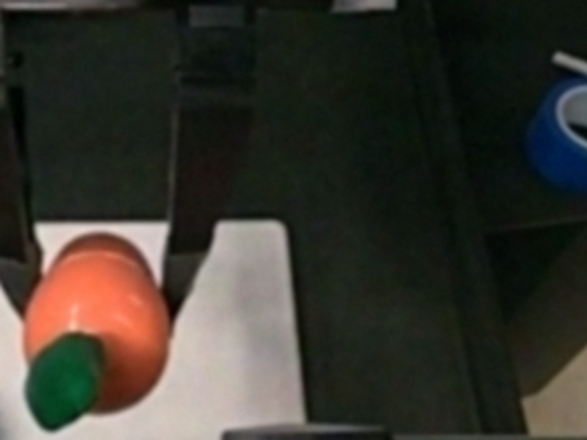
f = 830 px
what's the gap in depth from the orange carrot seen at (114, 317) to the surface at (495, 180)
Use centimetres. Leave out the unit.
64
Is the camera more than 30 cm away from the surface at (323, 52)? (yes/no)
yes
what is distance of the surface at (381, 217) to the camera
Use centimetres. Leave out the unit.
54
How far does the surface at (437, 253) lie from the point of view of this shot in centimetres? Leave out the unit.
53
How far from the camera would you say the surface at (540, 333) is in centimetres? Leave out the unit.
107
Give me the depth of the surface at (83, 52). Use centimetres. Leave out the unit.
59
